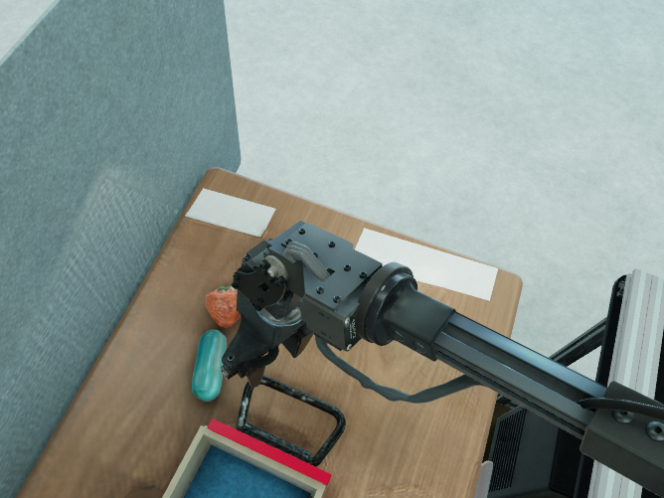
The real-world distance between pixel (661, 43) and the teal capsule at (209, 362) is approximately 191.2 cm.
The real-world distance between pixel (423, 325) and pixel (372, 396) is approximately 29.2 cm.
The real-world distance between pixel (182, 192) and pixel (16, 150) is approximately 29.1 cm.
The real-world distance between pixel (122, 350) and pixel (147, 385) is approximately 4.6 cm.
Between the teal capsule at (209, 362) and pixel (423, 325), the one lying at greater depth is the teal capsule at (209, 362).
The depth of pixel (372, 396) is 57.1 cm.
Along the camera's viewing axis, pixel (661, 43) is 183.6 cm out.
Weighing pixel (147, 385) against pixel (182, 192) for camera distance, the nearer is pixel (147, 385).
